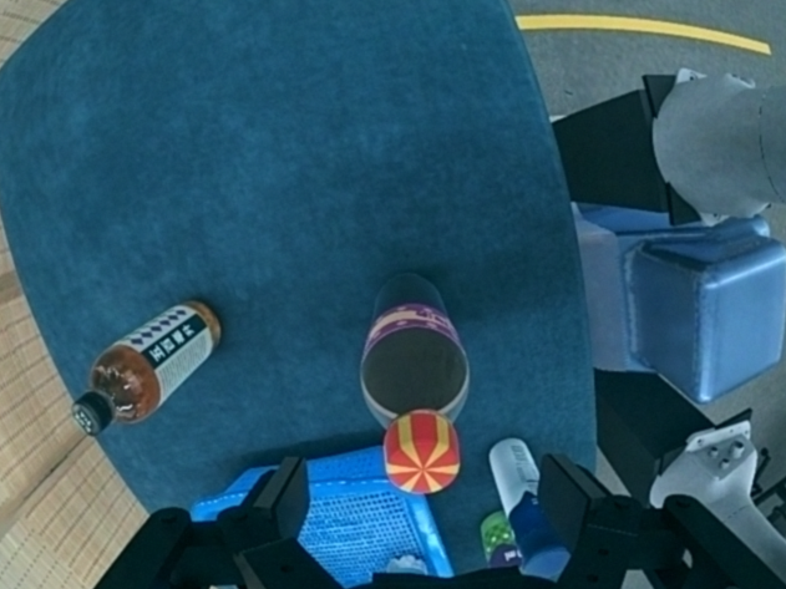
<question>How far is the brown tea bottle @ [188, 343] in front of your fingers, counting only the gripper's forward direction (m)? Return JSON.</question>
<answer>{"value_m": 0.177}</answer>
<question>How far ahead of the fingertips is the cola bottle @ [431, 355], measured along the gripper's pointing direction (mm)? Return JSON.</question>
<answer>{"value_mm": 58}</answer>
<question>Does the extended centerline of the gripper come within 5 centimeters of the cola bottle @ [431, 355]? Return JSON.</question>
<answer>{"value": true}</answer>
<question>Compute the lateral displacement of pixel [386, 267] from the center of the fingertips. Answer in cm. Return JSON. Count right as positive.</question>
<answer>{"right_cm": -2.0}</answer>
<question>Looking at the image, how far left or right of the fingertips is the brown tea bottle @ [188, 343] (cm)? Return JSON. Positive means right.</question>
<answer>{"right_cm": -19.9}</answer>
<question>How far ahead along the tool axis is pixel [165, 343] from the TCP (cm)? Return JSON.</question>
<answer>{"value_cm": 14.7}</answer>
